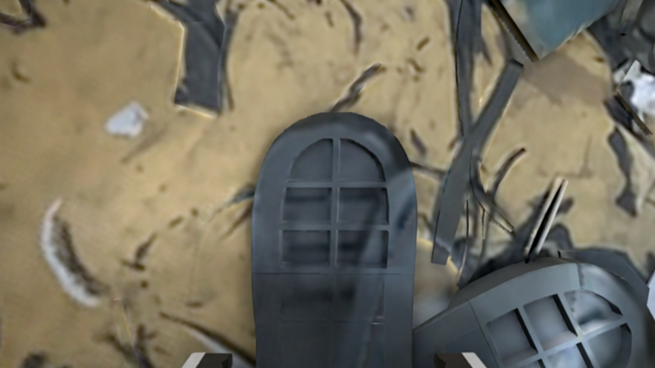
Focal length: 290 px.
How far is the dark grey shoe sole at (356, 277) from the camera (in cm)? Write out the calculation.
Actual span ~ 7.0 cm
Edges: (251, 277), (414, 277)
Span in pixels = 414 - 251 = 163 px
Distance = focal length * actual span / span in pixels = 290 * 7.0 / 163 = 12.5 cm
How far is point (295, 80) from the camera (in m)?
0.143
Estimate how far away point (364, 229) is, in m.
0.125
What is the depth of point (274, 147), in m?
0.126
